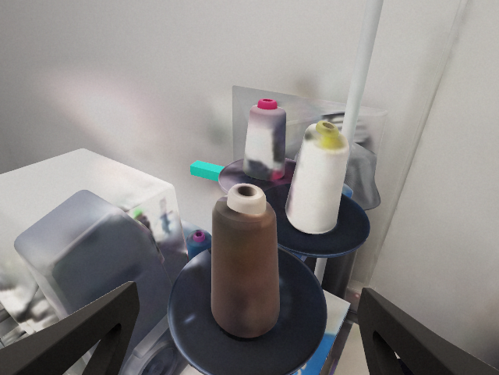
how far is the white thread cone @ (306, 216) in front of gripper along the direction its pointing
(in mm) Still 205 mm.
Give the lateral move that would center the gripper on the white thread cone @ (306, 216). (in mm) Roughly 57 mm to the right.
To get my fingers lined up with the thread cone @ (267, 165), which way and how far do I move sideways (mm)? My estimate is 14 mm to the right.
Determine the axial distance between the fingertips and the thread cone @ (267, 165). (in mm) Estimated 338 mm.
Point (78, 226): how far in front of the fingers, along the direction the hand points (mm)? Estimated 165 mm.
